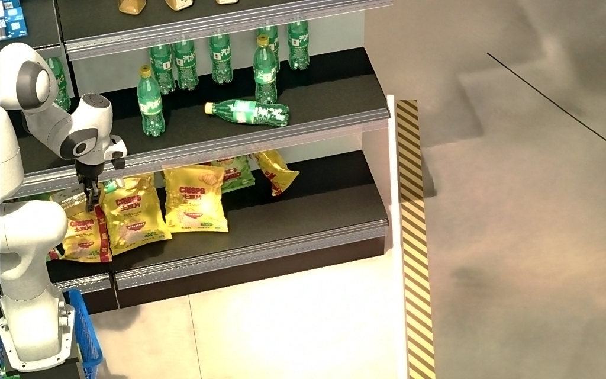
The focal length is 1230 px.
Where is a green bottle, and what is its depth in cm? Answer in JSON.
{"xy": [221, 42], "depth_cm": 342.1}
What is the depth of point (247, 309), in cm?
378.3
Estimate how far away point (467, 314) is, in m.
3.754
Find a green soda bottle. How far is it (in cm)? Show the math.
Position in the image: (145, 86)
Endpoints: (139, 107), (162, 103)
Span in pixels = √((162 − 139)² + (107 − 103)²) = 23 px
True span ≈ 6.1 cm
Depth = focal length × true span ÷ span in pixels = 1230 × 6.1 ÷ 23 = 326.2 cm
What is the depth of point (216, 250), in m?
3.683
